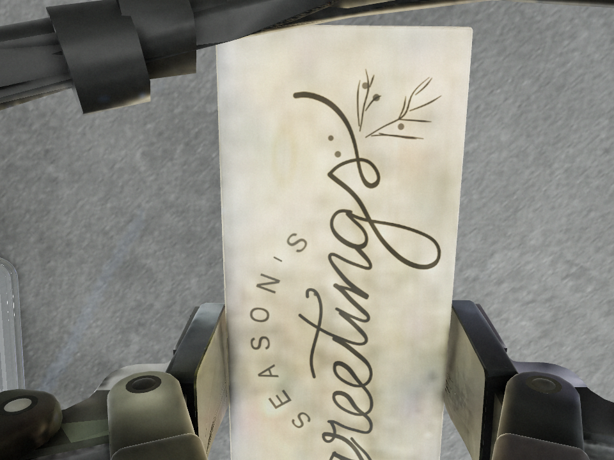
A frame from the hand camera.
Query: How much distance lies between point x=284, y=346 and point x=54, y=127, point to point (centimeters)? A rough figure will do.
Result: 16cm
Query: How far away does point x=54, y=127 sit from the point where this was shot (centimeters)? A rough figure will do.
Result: 24cm
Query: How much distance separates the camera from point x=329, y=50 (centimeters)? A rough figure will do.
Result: 11cm
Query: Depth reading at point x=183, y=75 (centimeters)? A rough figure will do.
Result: 23cm
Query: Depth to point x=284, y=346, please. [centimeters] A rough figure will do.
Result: 13cm
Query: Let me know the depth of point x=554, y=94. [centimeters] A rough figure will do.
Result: 23cm
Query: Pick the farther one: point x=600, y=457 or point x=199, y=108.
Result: point x=199, y=108
